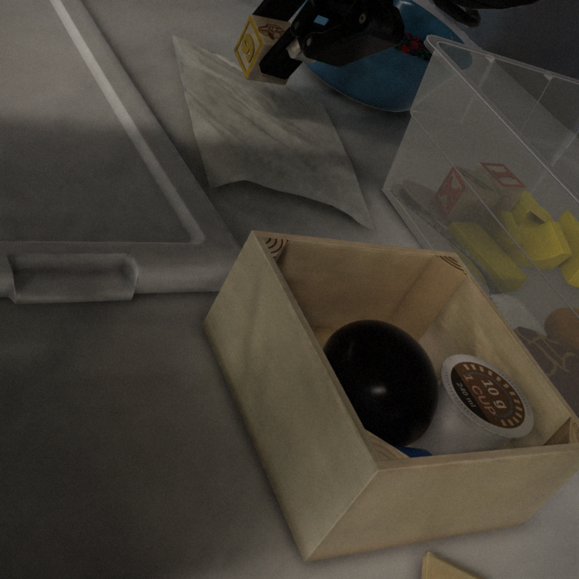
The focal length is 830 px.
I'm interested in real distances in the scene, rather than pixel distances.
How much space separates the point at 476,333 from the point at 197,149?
22.4 cm

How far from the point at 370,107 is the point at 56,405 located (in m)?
0.479

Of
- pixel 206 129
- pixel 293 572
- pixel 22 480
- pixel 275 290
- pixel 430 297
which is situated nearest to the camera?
pixel 22 480

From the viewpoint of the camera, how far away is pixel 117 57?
58.8 centimetres

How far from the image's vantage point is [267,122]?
599 mm

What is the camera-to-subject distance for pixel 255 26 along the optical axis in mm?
530

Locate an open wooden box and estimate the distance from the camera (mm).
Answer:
[315, 465], 327 mm

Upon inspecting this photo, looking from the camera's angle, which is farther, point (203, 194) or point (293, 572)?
point (203, 194)

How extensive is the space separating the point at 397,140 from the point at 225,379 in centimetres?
37.6

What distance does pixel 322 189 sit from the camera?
21.90 inches

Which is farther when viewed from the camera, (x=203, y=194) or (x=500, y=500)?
(x=203, y=194)

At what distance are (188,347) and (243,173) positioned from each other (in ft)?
0.530

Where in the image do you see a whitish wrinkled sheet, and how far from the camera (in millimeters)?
[267, 121], 600 millimeters

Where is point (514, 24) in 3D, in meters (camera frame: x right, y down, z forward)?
(0.274, -0.322, 1.007)

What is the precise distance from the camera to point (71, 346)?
14.26 inches

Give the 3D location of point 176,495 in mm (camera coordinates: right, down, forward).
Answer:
(-45, 81, 328)

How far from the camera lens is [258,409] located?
364 mm

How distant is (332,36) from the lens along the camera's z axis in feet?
1.543

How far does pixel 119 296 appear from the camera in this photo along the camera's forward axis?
1.298 ft
